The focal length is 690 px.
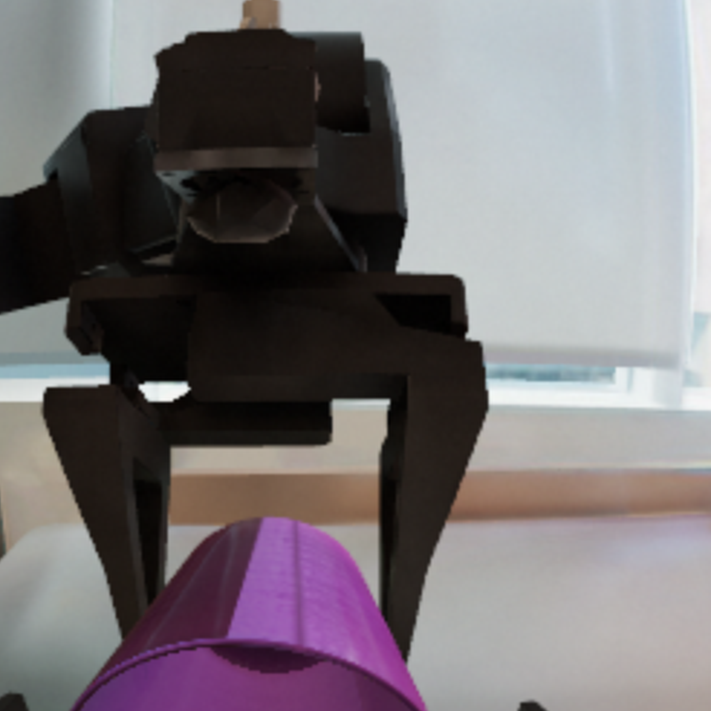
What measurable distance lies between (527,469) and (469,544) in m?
0.14

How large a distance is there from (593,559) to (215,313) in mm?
670

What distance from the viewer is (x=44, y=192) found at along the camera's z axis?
446 millimetres

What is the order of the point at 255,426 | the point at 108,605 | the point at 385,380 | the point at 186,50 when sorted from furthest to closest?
the point at 108,605 > the point at 255,426 > the point at 385,380 > the point at 186,50

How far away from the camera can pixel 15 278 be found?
1.482 feet

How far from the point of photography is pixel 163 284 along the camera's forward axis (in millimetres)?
166

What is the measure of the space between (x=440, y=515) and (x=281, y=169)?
90 mm

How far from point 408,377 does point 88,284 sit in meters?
0.08

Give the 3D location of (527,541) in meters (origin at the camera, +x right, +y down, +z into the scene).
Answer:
(0.202, 0.212, 0.766)

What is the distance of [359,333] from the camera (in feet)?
0.55

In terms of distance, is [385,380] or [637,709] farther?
[637,709]

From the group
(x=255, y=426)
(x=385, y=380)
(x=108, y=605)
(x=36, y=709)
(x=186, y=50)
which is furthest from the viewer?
(x=108, y=605)

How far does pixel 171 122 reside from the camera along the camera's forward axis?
10.2cm

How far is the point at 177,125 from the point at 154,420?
0.11m

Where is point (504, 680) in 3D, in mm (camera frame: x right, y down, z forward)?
(119, 248, 486)

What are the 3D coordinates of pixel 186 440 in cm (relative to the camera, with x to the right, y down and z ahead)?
(-5.3, 2.6, 21.0)

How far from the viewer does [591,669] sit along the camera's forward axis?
497 millimetres

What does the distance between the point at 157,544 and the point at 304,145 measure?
5.02 inches

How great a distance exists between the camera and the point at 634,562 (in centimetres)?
70.4

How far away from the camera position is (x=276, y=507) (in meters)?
0.82

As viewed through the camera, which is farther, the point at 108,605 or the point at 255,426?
the point at 108,605

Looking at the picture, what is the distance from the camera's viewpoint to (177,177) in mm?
108

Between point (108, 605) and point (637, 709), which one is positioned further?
point (108, 605)
